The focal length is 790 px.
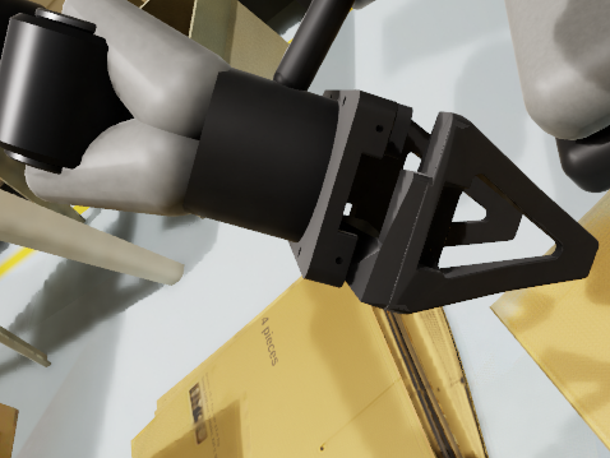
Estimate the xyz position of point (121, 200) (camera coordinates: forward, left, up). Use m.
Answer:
(0.295, 0.068, 0.010)

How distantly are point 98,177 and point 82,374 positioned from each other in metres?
1.325

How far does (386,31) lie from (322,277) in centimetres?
111.9

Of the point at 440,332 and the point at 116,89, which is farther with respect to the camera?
the point at 440,332

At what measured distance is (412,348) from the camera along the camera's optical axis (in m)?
0.903

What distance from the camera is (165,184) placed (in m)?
0.281

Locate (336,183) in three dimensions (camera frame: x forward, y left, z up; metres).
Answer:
(0.255, -0.010, 0.015)

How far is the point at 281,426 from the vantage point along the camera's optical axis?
980mm

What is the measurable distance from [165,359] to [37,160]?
1079mm

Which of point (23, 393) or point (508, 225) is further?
point (23, 393)

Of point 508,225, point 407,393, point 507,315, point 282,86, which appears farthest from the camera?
point 407,393

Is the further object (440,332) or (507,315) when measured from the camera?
(440,332)

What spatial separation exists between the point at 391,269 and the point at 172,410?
3.210 ft

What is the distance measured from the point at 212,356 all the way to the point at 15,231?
384 millimetres

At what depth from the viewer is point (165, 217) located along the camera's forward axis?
1591 mm

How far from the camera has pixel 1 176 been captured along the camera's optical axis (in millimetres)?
1726

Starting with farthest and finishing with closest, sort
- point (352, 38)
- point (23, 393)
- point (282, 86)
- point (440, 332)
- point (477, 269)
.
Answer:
point (23, 393) → point (352, 38) → point (440, 332) → point (282, 86) → point (477, 269)

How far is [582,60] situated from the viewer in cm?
67.1

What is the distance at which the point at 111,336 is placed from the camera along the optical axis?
1520 millimetres

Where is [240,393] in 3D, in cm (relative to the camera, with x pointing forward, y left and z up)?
(107.1, 8.8, -22.5)

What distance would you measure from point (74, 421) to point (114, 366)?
0.130 metres

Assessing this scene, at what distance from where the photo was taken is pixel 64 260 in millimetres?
1871

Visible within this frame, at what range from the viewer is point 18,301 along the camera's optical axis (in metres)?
1.964
